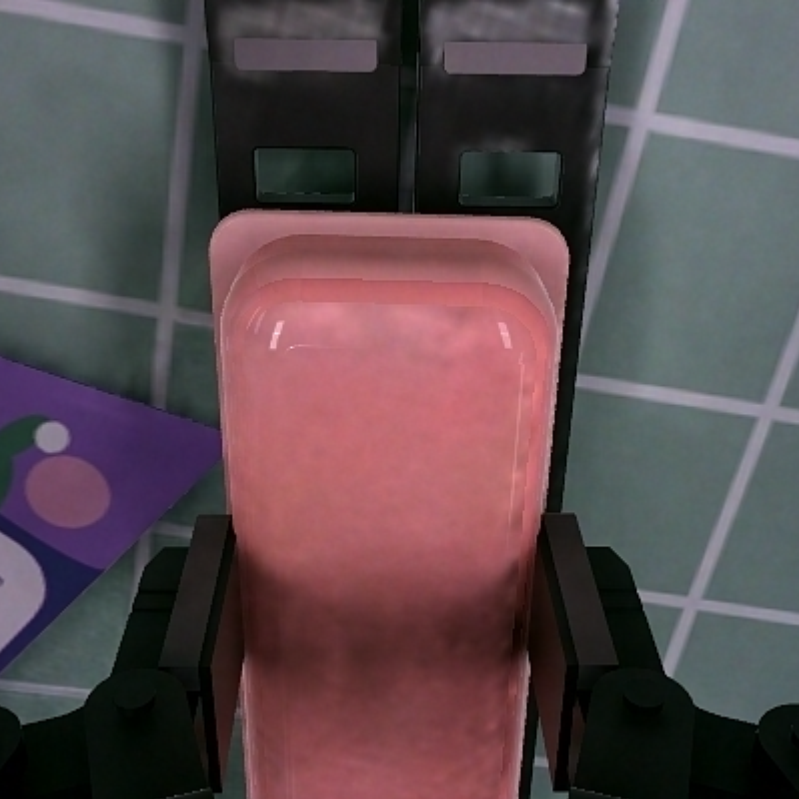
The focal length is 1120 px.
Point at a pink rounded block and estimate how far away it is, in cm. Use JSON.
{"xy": [413, 355], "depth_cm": 14.4}
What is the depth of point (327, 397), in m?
0.15
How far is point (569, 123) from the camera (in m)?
0.17
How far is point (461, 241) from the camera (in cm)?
15.4
